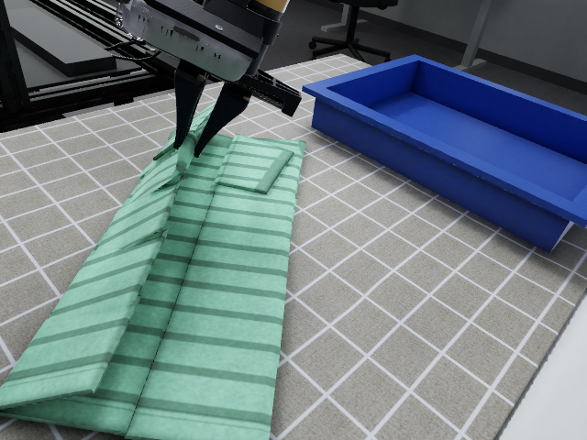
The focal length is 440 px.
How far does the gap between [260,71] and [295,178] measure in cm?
14.0

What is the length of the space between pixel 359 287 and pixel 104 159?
0.324m

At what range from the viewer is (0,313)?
328 mm

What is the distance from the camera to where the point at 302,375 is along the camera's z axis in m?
0.315

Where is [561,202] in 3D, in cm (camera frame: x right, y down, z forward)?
(26.0, -1.7, 42.8)

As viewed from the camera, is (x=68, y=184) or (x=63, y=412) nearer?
(x=63, y=412)

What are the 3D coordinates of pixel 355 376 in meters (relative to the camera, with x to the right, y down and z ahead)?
(0.045, 0.113, 0.320)

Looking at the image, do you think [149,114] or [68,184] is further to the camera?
[149,114]

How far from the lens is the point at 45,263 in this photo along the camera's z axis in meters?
0.371

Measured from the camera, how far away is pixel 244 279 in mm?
369

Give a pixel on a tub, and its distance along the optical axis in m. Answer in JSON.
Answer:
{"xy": [503, 137], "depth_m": 0.667}

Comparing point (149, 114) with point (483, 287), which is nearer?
point (483, 287)

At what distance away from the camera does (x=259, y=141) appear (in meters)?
0.551

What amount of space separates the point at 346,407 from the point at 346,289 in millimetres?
110

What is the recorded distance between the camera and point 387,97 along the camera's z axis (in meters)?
0.728

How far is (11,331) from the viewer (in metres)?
0.317

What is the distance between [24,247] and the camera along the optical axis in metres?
0.382

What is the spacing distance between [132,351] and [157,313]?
0.036 m
